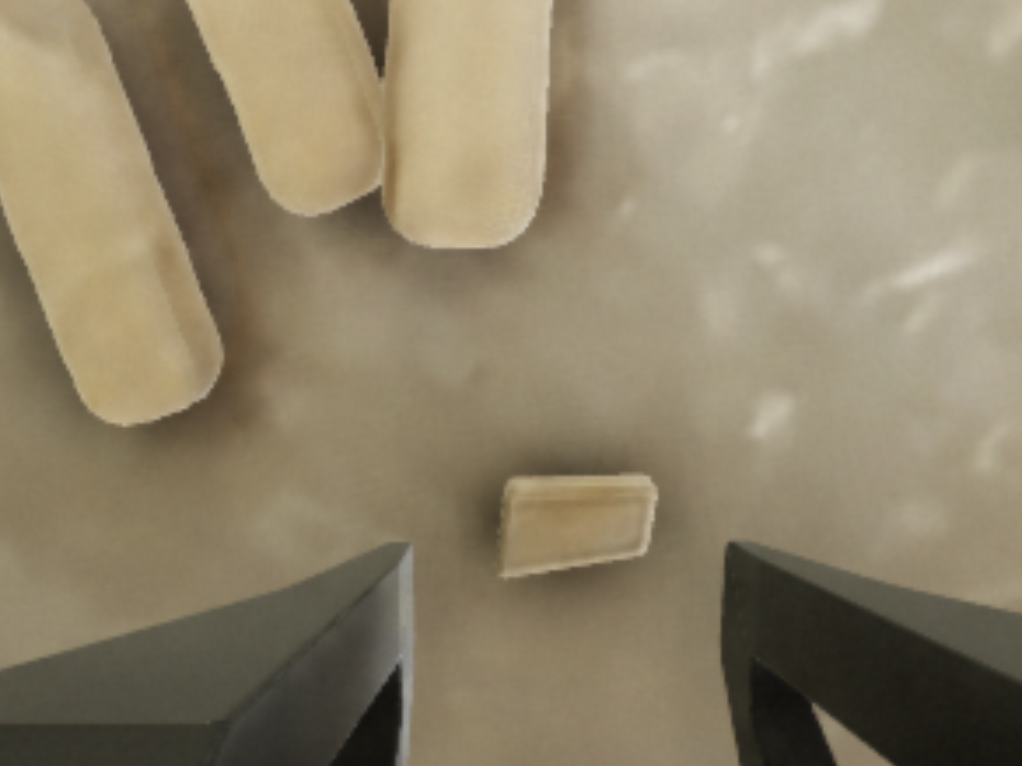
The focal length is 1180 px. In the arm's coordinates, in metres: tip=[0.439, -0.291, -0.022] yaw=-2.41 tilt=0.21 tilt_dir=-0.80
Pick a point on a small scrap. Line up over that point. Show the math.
Small scrap: pixel (575, 508)
Where the gripper would land: (560, 546)
Offset right in the image ≈ 0.002 m
Offset up in the image ≈ 0.005 m
Image right, in the arm's axes = (cos(yaw), sin(yaw)) = (cos(-2.41), sin(-2.41)) = (-0.744, -0.668)
Image up, in the arm's axes = (-sin(yaw), cos(yaw)) = (0.668, -0.744)
Move = offset right × image right + offset up × image up = 0.002 × (-0.744, -0.668) + 0.005 × (0.668, -0.744) = (0.002, -0.005) m
New position = tip + move = (0.439, -0.291) + (0.002, -0.005) = (0.441, -0.296) m
Length of the move = √(0.002² + (-0.005)²) = 0.005 m
Lined up before the move (within 0.02 m)? 0.005 < 0.02, so yes
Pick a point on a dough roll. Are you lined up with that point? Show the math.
Dough roll: pixel (306, 47)
Where the gripper would land: (560, 546)
Offset right in the image ≈ -0.030 m
Offset up in the image ≈ 0.062 m
Image right, in the arm's axes = (cos(yaw), sin(yaw)) = (cos(-2.41), sin(-2.41)) = (-0.744, -0.668)
Image up, in the arm's axes = (-sin(yaw), cos(yaw)) = (0.668, -0.744)
Move = offset right × image right + offset up × image up = -0.030 × (-0.744, -0.668) + 0.062 × (0.668, -0.744) = (0.064, -0.026) m
New position = tip + move = (0.439, -0.291) + (0.064, -0.026) = (0.503, -0.317) m
Length of the move = √(0.064² + (-0.026)²) = 0.069 m
Lined up (within 0.02 m)? 0.069 ≥ 0.02, so no
